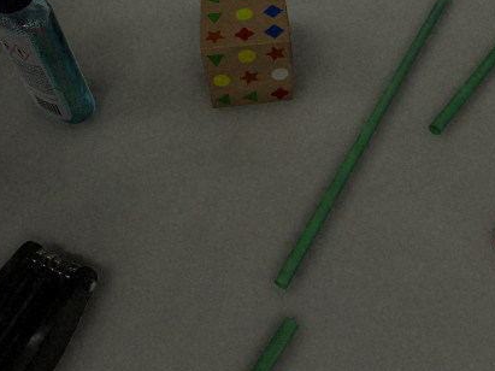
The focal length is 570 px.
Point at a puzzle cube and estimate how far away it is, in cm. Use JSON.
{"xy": [260, 75], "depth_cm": 35.2}
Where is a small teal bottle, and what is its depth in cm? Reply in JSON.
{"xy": [36, 49], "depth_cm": 32.3}
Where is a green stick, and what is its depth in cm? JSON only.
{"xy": [441, 119], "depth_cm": 34.2}
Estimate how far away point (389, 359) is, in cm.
26.8
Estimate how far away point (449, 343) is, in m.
0.270
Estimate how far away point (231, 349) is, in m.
0.277
